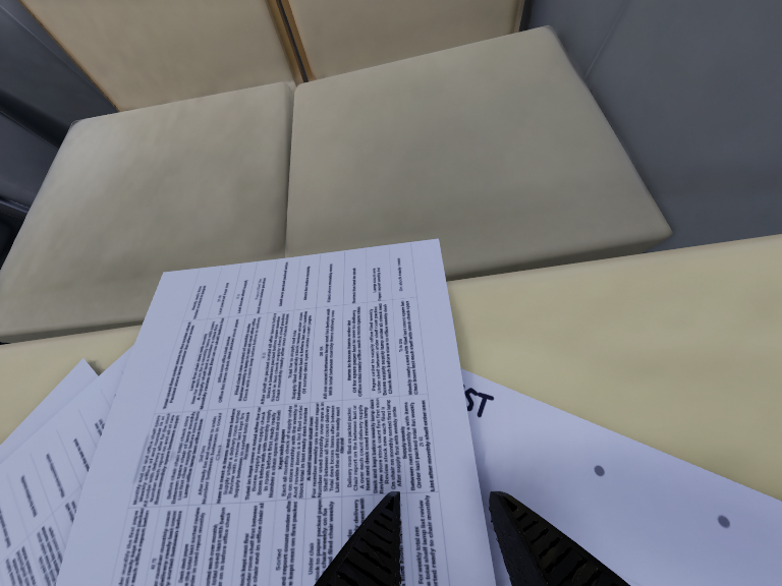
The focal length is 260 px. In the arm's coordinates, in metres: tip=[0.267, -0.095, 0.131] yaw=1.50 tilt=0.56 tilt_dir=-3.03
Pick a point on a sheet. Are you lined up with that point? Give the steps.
Sheet: pixel (64, 391)
Where the gripper would land: (438, 462)
Gap right in the picture: about -0.239 m
Gap up in the picture: about 0.031 m
Picture right, in the arm's axes = (cos(yaw), sin(yaw)) = (cos(1.50), sin(1.50)) = (0.071, 0.997)
Picture up, in the arm's axes = (-sin(yaw), cos(yaw)) = (-0.997, 0.071)
Move = gap right * picture right + gap up * picture up = -0.239 * (0.071, 0.997) + 0.031 * (-0.997, 0.071) = (-0.048, -0.236) m
New position = tip + move = (0.267, -0.095) + (-0.048, -0.236) = (0.219, -0.331) m
Distance to move = sqrt((-0.048)^2 + (-0.236)^2) = 0.241 m
Lined up (within 0.02 m)? 0.241 >= 0.02, so no
